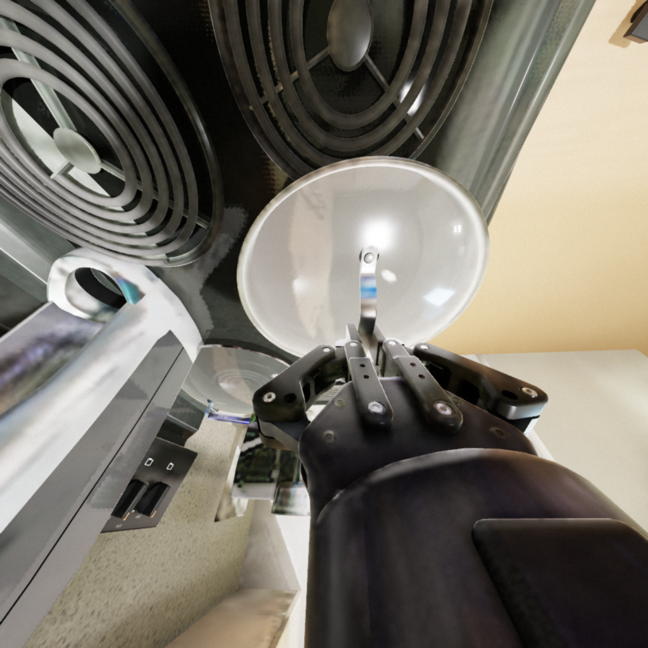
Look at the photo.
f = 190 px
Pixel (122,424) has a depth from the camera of 0.21 meters.
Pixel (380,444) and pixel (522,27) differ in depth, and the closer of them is pixel (380,444).
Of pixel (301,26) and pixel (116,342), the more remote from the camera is pixel (116,342).
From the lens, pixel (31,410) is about 0.15 meters away.
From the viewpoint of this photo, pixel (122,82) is 0.13 meters away.
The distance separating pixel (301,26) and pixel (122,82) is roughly 0.13 meters.
